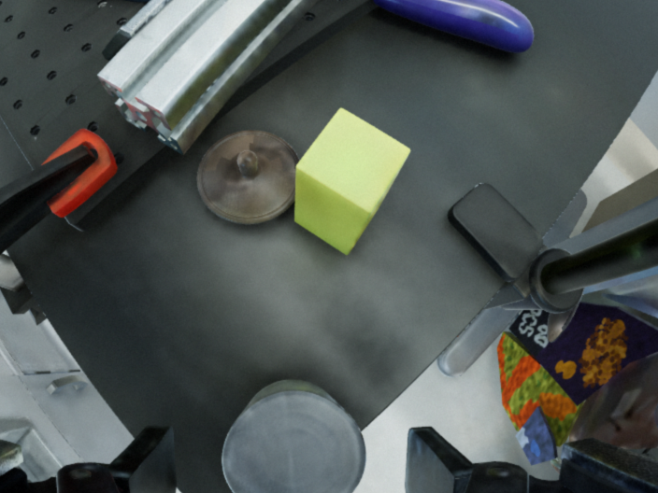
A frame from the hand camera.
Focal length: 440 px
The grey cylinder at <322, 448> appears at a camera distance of 125 millimeters.
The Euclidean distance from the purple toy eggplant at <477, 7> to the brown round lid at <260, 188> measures 159 millimeters.
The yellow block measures 33 millimeters across.
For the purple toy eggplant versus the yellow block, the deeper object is the purple toy eggplant.
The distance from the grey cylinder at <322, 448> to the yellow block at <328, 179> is 86 millimeters.
